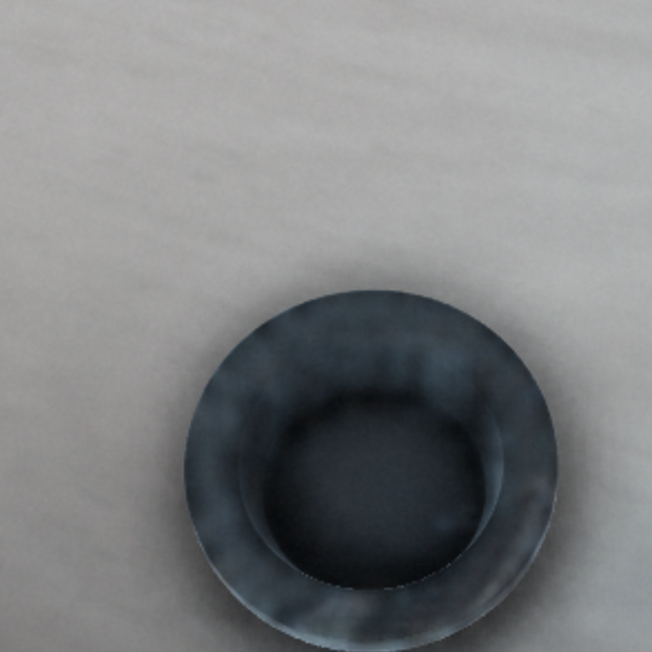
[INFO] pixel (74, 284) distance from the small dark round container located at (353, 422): 3.8 cm.
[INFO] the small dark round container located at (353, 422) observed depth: 27.3 cm.
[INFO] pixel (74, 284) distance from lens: 28.5 cm.
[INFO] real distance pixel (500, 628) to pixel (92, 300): 6.2 cm.
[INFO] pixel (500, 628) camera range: 26.6 cm.
